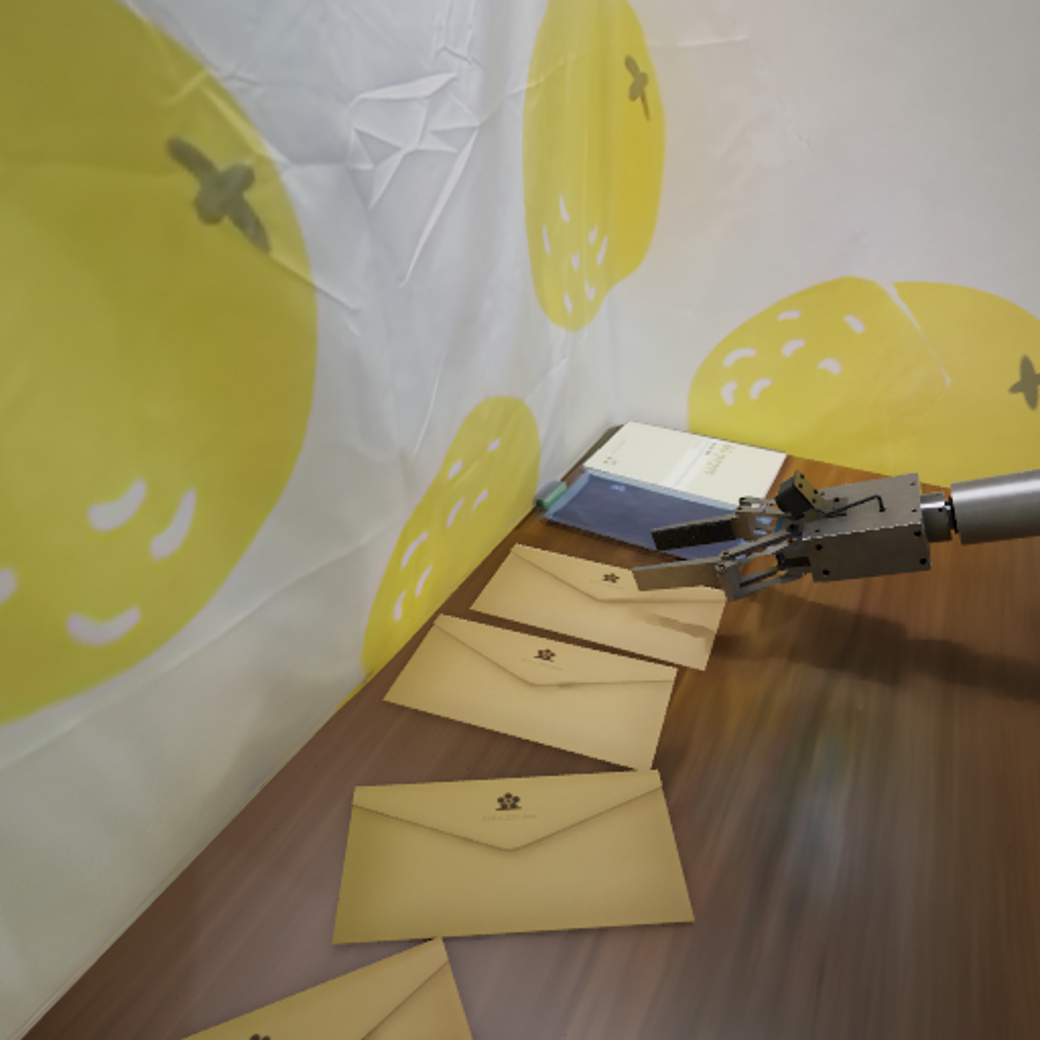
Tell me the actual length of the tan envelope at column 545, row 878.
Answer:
approx. 0.211 metres
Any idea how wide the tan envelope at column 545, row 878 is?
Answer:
approx. 0.104 metres
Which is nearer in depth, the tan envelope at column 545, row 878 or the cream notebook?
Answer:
the tan envelope
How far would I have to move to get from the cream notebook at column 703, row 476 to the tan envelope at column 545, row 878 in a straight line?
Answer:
approx. 0.513 metres
